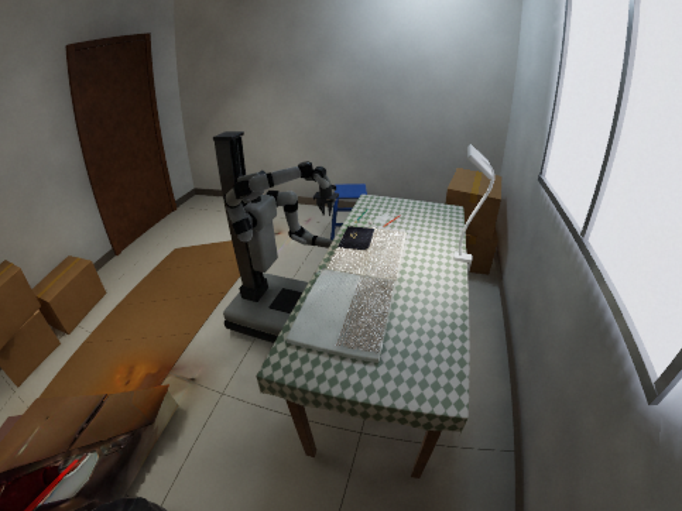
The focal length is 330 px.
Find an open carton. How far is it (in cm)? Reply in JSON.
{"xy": [112, 476], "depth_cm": 92.0}
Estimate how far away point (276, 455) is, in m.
1.34
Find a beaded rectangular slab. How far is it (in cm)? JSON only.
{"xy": [389, 263], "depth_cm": 143.6}
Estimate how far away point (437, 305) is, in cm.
125.3
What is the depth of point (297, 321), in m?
1.13
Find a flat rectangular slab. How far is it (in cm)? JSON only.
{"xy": [346, 328], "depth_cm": 111.4}
